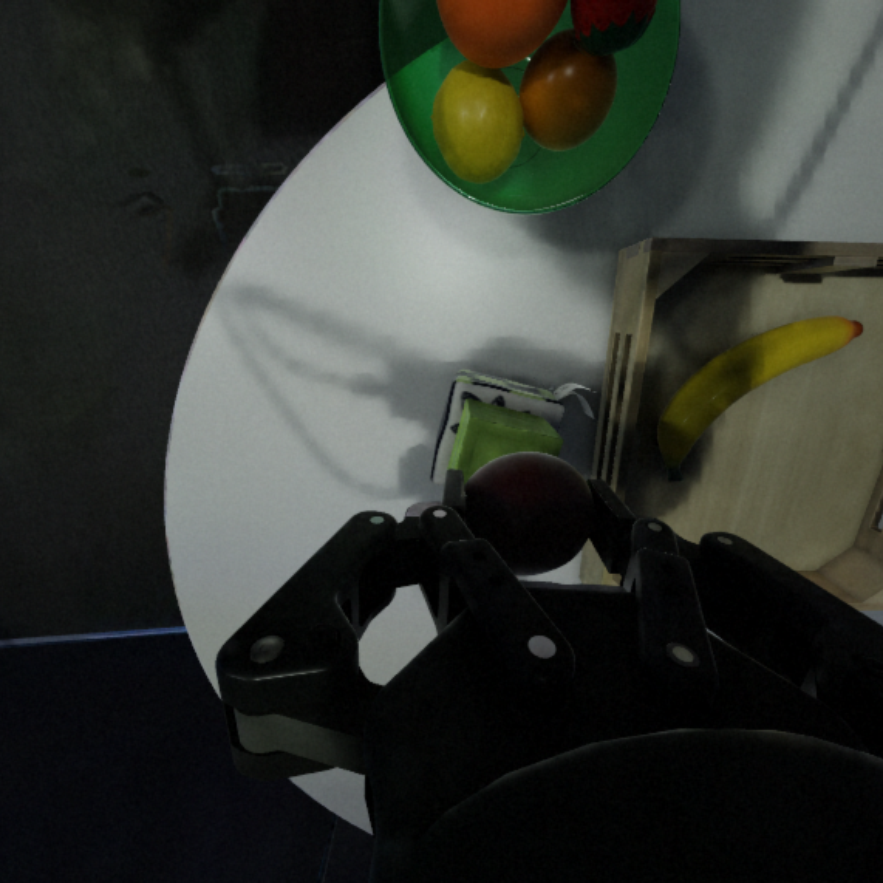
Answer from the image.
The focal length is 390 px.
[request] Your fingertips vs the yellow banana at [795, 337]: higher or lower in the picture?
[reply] The fingertips are lower in the picture.
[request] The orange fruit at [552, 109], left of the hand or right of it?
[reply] Right, as far as I can tell.
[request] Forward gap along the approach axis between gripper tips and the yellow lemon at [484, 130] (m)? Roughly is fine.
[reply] About 0.12 meters along the axis.
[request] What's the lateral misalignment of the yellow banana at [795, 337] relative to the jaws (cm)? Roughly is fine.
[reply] 22 centimeters right, approximately.
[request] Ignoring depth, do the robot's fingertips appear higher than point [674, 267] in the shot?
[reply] No.
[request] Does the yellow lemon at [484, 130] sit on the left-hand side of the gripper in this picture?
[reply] Yes.
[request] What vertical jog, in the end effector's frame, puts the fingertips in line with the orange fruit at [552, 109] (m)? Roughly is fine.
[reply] Move 0.19 meters up.
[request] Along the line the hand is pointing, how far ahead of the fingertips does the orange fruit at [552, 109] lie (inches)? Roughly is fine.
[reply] About 5 inches, forward only.
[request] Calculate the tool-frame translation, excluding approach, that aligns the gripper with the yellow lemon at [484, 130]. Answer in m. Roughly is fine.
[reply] Move 0.01 meters left and 0.17 meters up.
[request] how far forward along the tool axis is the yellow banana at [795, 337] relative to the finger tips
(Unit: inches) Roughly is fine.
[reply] 6 inches forward.
